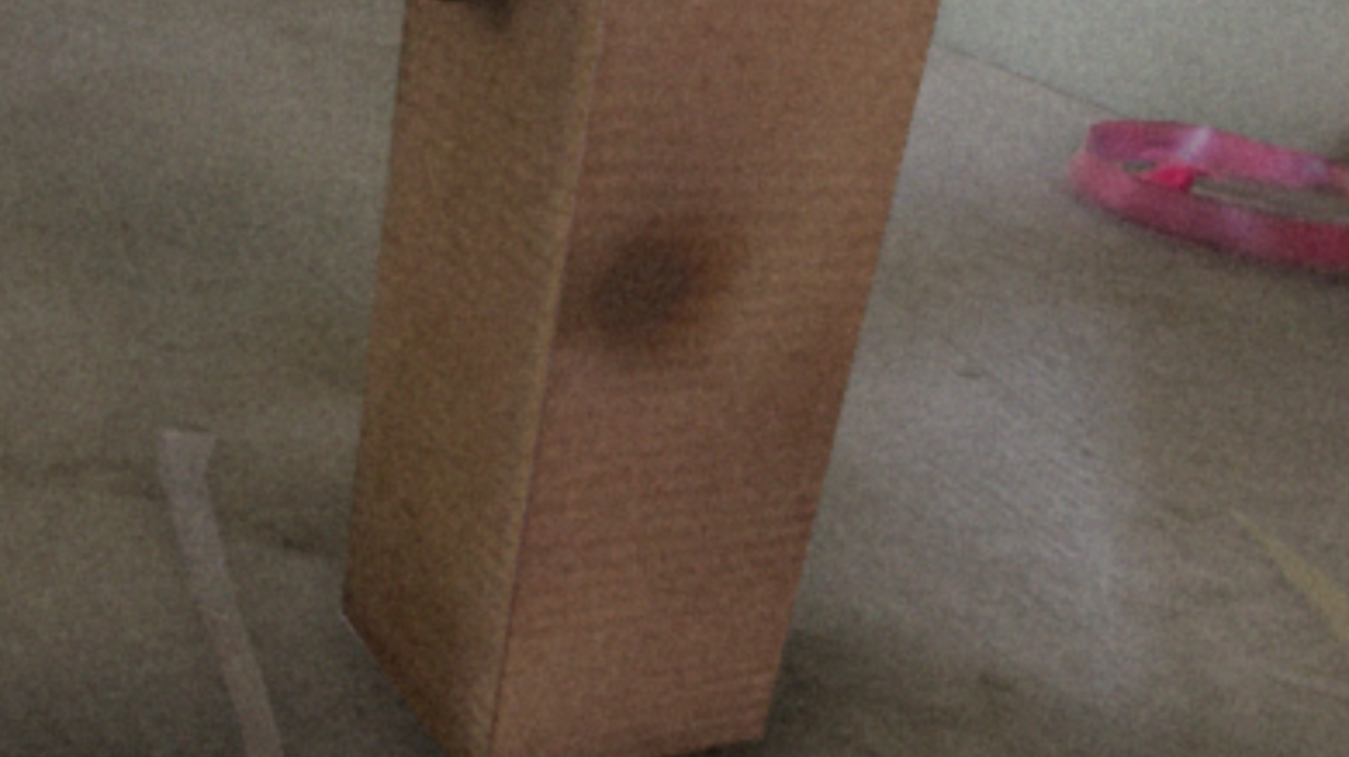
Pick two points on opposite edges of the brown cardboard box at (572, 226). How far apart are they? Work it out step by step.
Actual size ~ 7.7 cm
Edge pixels: (384, 187), (871, 289)
Apparent size = sqrt((871 - 384)**2 + (289 - 187)**2) = 498 px
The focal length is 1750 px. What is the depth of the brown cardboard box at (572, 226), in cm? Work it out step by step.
Distance = focal length * actual size / apparent size = 1750 * 7.7 / 498 = 27.1 cm
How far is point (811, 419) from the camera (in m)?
0.271
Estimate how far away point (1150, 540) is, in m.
0.411
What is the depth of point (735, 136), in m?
0.237
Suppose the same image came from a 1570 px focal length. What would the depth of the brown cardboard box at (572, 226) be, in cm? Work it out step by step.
Distance = focal length * actual size / apparent size = 1570 * 7.7 / 498 = 24.3 cm
